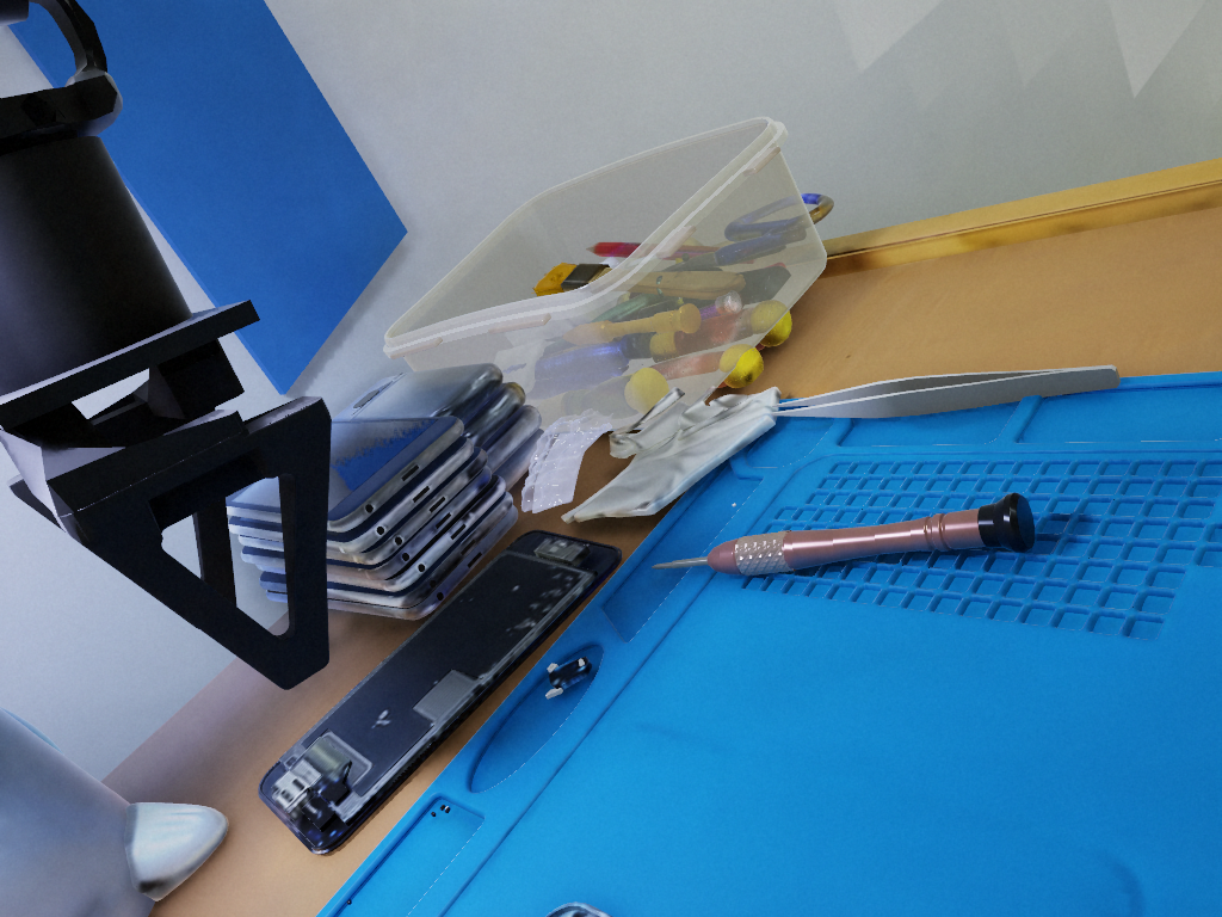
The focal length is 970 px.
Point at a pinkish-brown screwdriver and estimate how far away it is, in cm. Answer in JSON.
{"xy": [992, 531], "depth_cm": 23.9}
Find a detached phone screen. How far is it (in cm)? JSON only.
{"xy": [534, 585], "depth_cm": 34.7}
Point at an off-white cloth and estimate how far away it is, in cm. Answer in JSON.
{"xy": [713, 435], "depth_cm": 35.9}
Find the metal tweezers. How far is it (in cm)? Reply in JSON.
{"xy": [940, 399], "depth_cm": 31.1}
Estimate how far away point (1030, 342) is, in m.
0.33
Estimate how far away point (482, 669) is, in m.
0.32
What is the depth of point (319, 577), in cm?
27.2
